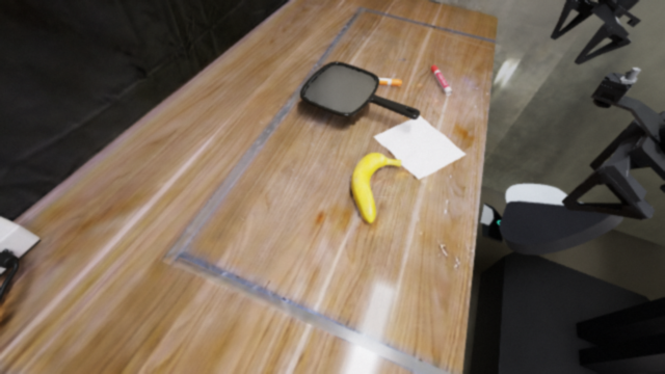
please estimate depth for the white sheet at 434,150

25.7 in

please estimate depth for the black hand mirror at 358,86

26.9 in

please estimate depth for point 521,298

43.6 in

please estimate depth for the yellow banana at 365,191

20.8 in

